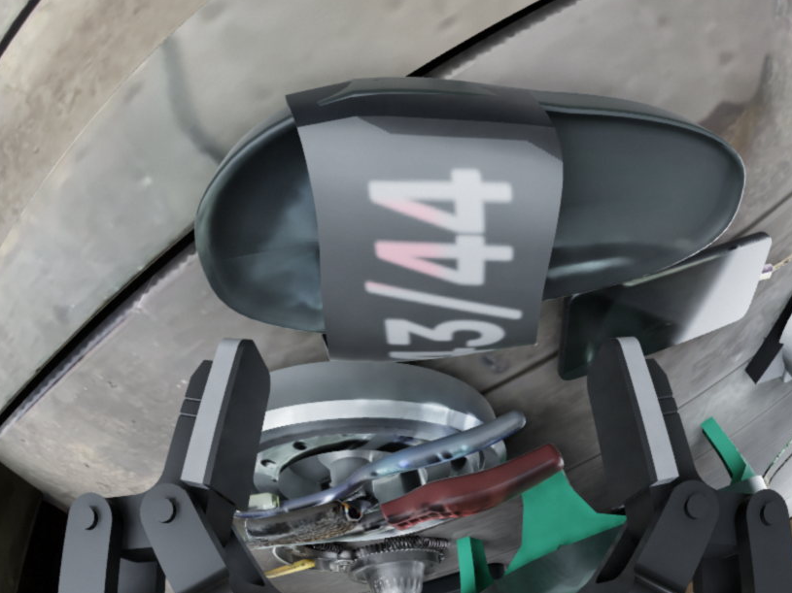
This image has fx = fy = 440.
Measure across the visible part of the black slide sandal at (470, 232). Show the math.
Physical span: about 8.6 cm
Edges: (470, 81), (470, 354)
Apparent span = 354 - 81 = 273 px
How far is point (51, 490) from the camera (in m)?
0.274
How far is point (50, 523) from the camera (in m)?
0.275
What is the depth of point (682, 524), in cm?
6.1
